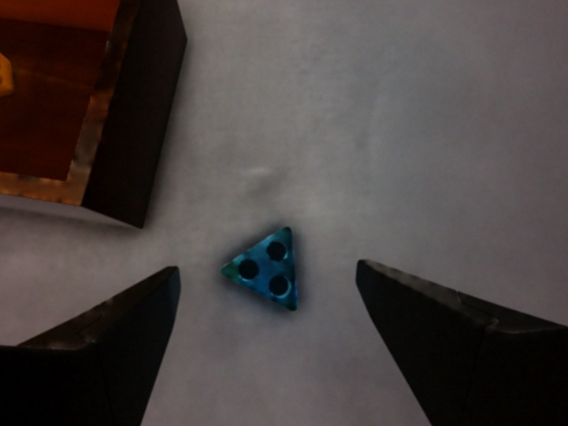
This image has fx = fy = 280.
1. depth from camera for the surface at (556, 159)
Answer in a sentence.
It's roughly 208 millimetres from the lens.
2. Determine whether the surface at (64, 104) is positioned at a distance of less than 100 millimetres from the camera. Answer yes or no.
No.
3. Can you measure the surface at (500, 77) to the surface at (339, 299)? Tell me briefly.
Just about 190 millimetres.
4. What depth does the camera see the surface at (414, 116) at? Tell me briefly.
Around 202 millimetres.
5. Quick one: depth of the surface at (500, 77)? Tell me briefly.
About 216 millimetres from the camera.
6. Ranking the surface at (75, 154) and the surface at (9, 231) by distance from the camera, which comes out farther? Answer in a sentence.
I think the surface at (9, 231).
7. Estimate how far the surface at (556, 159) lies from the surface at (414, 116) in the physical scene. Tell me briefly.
About 93 millimetres apart.
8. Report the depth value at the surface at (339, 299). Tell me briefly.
172 millimetres or so.
